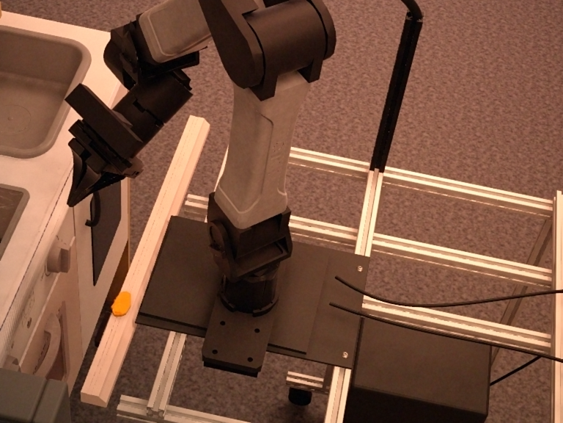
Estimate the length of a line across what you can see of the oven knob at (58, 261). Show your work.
Real size ≈ 4.1 cm
Opposite edges: (58, 273), (59, 241)
Size in the image = √((59 - 58)² + (273 - 241)²) = 32 px
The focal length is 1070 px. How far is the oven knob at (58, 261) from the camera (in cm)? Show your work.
Distance from the camera = focal length · real size / size in the image = 1070 · 4.1 / 32 = 137.1 cm
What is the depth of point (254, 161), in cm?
105.2
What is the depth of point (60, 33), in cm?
156.3
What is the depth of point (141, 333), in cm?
199.8
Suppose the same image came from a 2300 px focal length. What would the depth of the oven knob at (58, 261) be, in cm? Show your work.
Distance from the camera = focal length · real size / size in the image = 2300 · 4.1 / 32 = 294.7 cm
